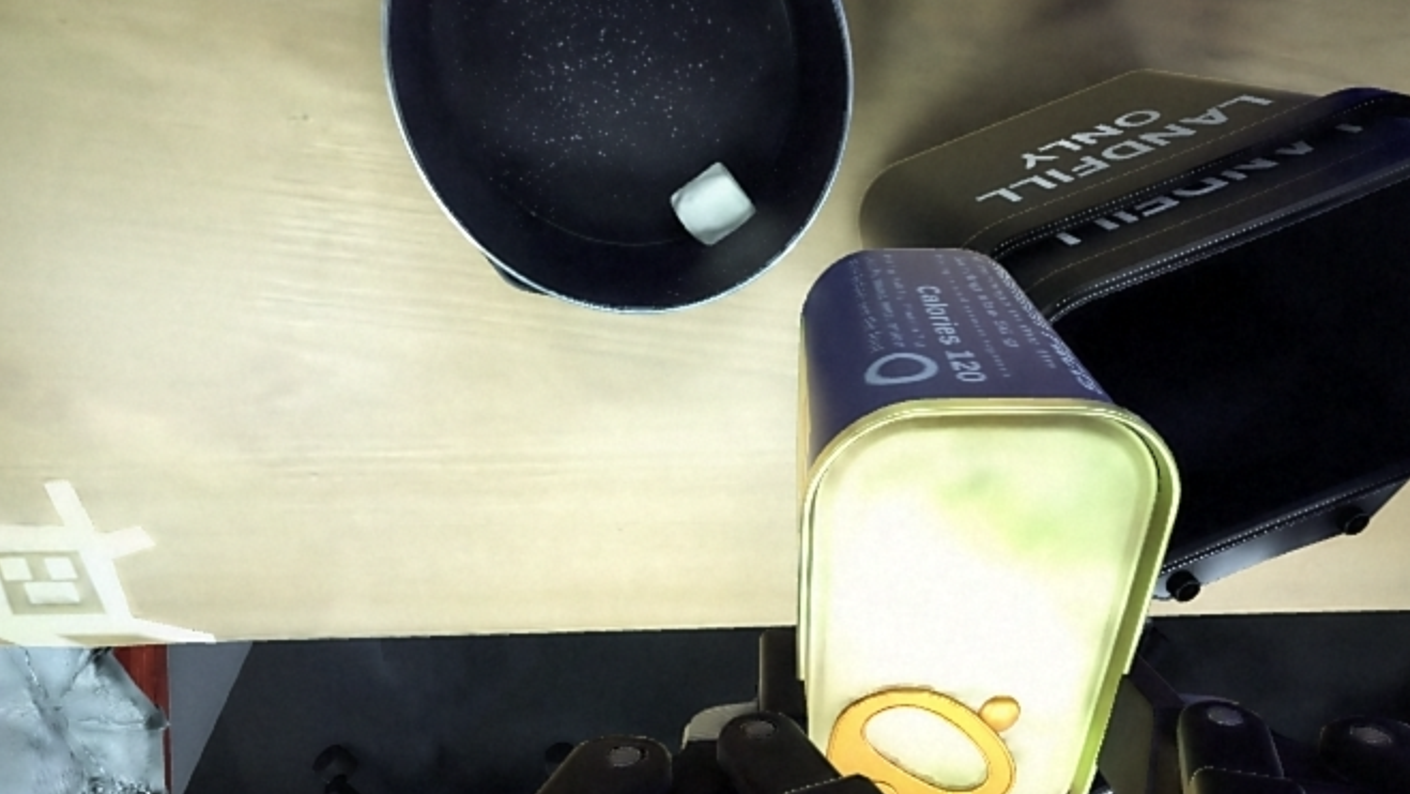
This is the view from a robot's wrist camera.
**Judging by the image, how wide do you think the white marshmallow is? Round it. Answer in a sentence.**
The white marshmallow measures 3 centimetres across.

**Which is the more distant of the rounded rectangular can and the black landfill bin seen at (1055, 182)? Answer in a sentence.**
Of the rounded rectangular can and the black landfill bin seen at (1055, 182), the one sitting further away is the black landfill bin.

**What's the straight distance from the black landfill bin seen at (1055, 182) over to the white marshmallow seen at (713, 217)? Round it. Answer in a sentence.**
The distance of the black landfill bin seen at (1055, 182) from the white marshmallow seen at (713, 217) is about 15 centimetres.

